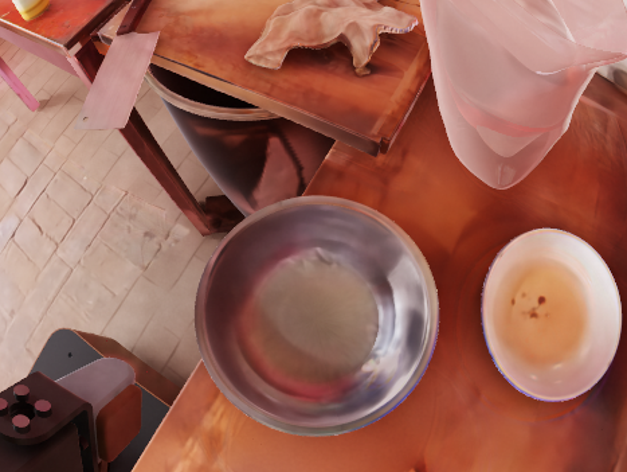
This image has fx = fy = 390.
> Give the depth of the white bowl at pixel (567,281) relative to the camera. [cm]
About 41.2 centimetres
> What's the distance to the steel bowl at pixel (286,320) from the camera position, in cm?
About 41.1 centimetres
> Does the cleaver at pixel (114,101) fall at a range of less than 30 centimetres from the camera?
No
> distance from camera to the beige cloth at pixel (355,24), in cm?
About 42.2 centimetres
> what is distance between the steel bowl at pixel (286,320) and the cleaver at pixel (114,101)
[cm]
About 34.5 centimetres
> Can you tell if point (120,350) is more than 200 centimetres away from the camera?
No
